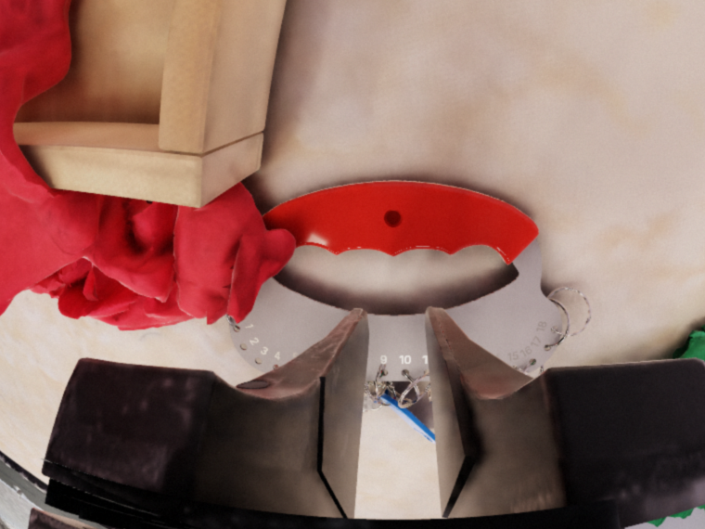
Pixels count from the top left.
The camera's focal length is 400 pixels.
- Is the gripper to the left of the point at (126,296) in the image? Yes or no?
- no
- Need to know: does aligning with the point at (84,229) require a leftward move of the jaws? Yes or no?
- yes
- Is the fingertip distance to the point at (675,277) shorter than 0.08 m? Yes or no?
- no
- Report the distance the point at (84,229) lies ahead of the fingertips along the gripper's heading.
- 0.005 m
